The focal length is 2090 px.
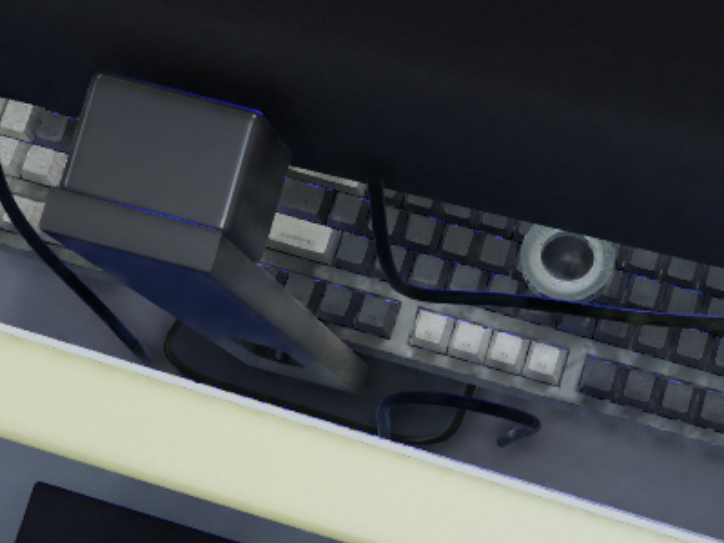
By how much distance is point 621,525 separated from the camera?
0.589m

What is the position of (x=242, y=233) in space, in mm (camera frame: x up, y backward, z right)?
(13, -713, -40)

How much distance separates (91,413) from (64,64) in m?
0.212

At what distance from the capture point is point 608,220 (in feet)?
2.631

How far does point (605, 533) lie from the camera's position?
0.589 metres

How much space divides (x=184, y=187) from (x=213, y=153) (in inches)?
0.59

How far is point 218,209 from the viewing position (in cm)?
69.8

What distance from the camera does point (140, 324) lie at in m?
1.084

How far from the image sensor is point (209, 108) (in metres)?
0.704

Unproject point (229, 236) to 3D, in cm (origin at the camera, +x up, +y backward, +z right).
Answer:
(1.1, -70.3, -4.4)

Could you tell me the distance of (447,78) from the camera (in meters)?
0.654

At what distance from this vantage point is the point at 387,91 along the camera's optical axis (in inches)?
27.26

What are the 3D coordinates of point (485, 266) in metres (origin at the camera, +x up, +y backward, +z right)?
(0.003, -1.019, 0.060)

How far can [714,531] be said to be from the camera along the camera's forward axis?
3.373 feet

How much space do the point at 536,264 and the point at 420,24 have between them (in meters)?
0.372

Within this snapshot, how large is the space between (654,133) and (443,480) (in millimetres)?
135
